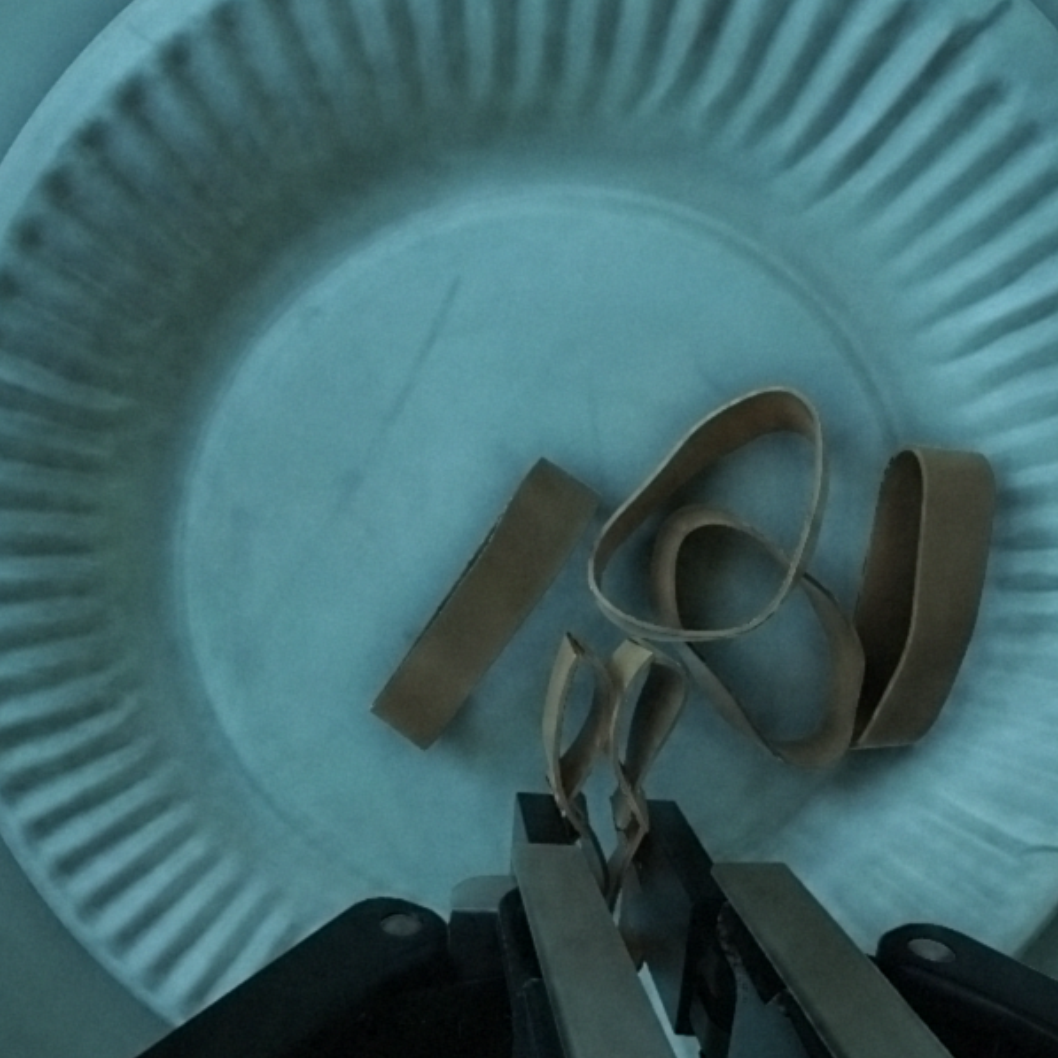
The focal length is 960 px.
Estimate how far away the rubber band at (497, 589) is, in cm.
17.0
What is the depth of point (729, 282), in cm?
17.0
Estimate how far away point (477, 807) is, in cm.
19.3
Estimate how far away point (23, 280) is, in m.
0.155
